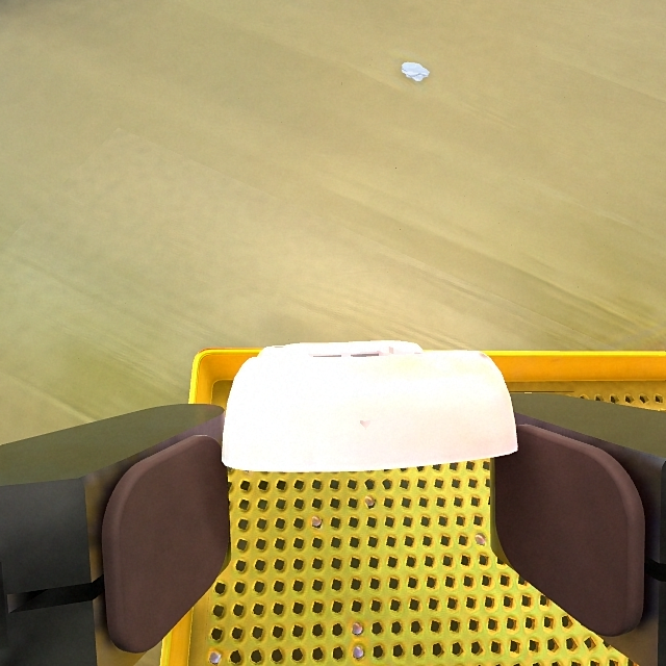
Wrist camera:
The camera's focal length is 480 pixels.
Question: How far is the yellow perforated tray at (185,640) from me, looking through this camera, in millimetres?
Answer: 158 mm.

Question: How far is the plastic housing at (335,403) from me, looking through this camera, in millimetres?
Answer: 77 mm.

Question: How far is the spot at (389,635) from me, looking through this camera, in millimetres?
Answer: 170 mm.

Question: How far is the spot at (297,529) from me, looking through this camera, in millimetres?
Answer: 182 mm.

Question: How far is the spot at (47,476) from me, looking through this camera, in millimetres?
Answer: 67 mm.

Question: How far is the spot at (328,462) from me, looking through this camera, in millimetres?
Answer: 75 mm.

